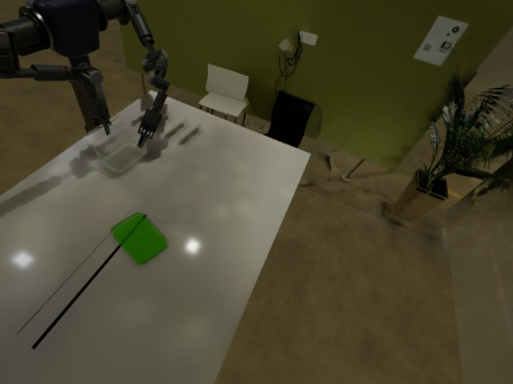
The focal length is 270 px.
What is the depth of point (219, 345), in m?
1.000
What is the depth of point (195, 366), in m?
0.949
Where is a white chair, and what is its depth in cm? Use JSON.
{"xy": [225, 82], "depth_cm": 284.3}
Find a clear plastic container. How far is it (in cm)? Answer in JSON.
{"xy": [123, 144], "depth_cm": 156.4}
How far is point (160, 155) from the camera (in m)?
1.561
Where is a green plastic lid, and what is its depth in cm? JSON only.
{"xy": [141, 247], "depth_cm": 118.7}
